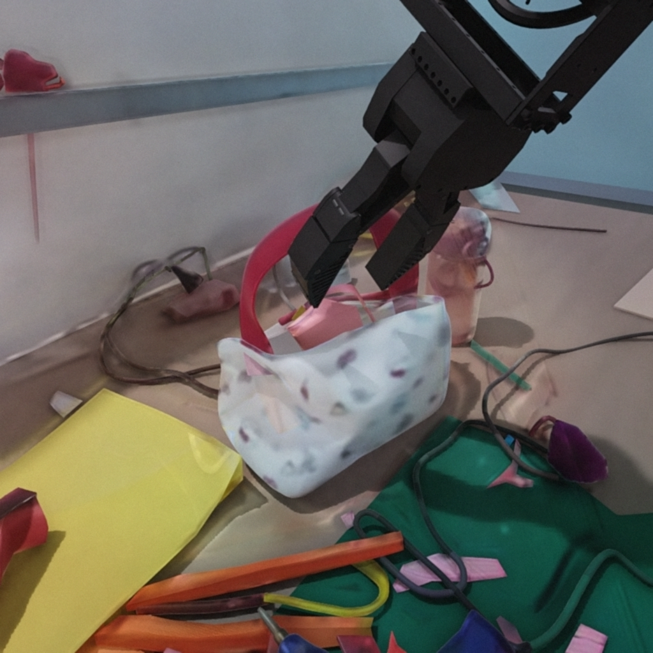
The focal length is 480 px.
Please tell me the depth of pixel [555, 13] as seen from the camera. In inches, please.
Roughly 8.4 in.
What is the depth value of the black glue gun cable located at [399, 575]? In inches, please.
Roughly 13.3 in.
Please report the distance between the lens and the white basket located at [338, 413]. In inches, please.
Roughly 15.0 in.
I need to know: is the long orange strip located at [264, 570] over 30 in from the camera? Answer yes or no.
No.
Which would the camera see as farther away: pixel [412, 96] or pixel [425, 481]?
Pixel [425, 481].
Tell me how far it is between the long orange strip located at [264, 570] and the black glue gun cable located at [399, 575]. In inches, please.
Roughly 3.7 in.
Length of the straight line joining pixel [145, 646] and the white basket located at [338, 413]? In inches, please.
Roughly 7.8 in.
Depth to pixel [537, 587], please. In inches, please.
Roughly 13.3 in.
